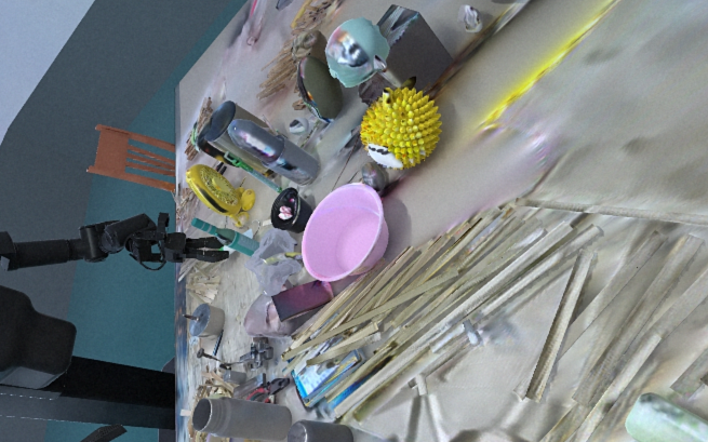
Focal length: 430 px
The yellow desk fan at (212, 197) appears at a camera distance of 1341mm.
The distance between the lens and the translucent bag at (271, 279) is 1044mm.
The picture puts the spiky yellow ball at (411, 129) at a depth of 938mm.
In camera coordinates, the bottle at (241, 136) has a depth of 1132mm.
The camera's distance to the dark purple case at (299, 294) comes out to 1055mm.
The depth at the pink basin at (349, 240) is 1089mm.
Pixel (428, 260) lies at roughly 890mm from the camera.
